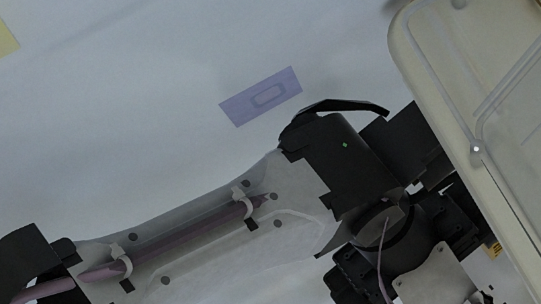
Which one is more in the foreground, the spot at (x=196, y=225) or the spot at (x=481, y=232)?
spot at (x=196, y=225)
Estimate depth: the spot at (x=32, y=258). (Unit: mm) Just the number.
661
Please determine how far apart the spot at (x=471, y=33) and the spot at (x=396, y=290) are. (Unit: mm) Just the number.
233
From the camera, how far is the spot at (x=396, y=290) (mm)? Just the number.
917
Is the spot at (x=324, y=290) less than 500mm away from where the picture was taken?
No.
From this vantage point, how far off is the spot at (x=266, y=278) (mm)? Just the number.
1039
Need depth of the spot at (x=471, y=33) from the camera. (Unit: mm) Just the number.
771
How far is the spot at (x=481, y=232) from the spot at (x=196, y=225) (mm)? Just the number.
308
